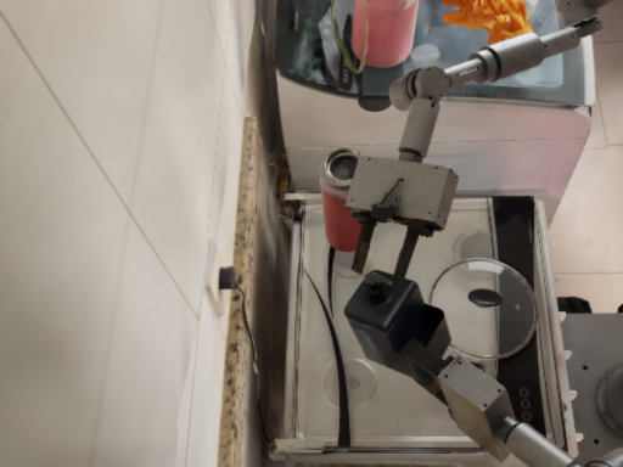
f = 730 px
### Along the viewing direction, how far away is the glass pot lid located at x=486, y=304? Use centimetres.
approx. 133cm

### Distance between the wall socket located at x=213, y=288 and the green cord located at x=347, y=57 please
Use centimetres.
approx. 59cm

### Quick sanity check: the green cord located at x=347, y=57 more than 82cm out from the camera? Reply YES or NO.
YES

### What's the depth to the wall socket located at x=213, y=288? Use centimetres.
approx. 110cm

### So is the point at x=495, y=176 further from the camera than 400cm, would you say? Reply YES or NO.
NO

